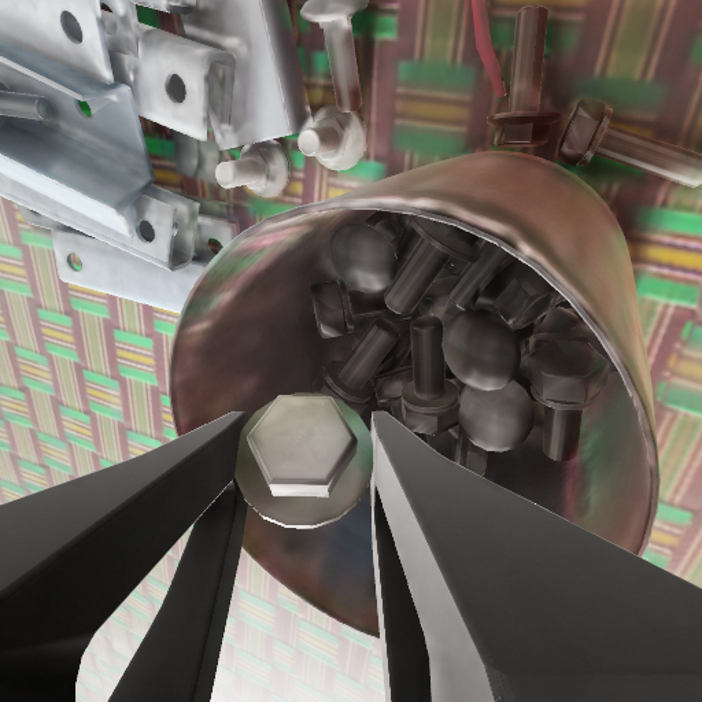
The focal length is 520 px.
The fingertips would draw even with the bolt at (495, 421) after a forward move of 2 in.
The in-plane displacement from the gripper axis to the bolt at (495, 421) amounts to 2 in right and 1 in down.
